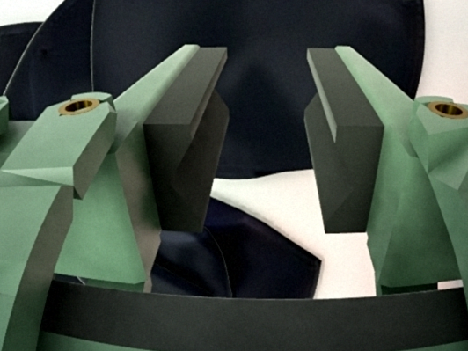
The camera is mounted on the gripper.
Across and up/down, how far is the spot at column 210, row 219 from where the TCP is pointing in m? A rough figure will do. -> left by 0.05 and down by 0.15
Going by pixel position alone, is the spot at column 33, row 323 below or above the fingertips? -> below
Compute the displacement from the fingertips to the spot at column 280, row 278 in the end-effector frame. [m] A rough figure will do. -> right by 0.01, down by 0.20 and forward by 0.11
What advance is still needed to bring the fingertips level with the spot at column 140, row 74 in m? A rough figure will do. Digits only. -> 0.14
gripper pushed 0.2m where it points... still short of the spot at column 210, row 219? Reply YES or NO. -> NO
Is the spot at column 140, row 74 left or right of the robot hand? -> left
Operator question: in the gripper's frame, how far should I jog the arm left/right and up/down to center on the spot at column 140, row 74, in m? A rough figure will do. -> left by 0.09 and down by 0.04
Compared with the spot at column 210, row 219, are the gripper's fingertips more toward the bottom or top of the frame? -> top
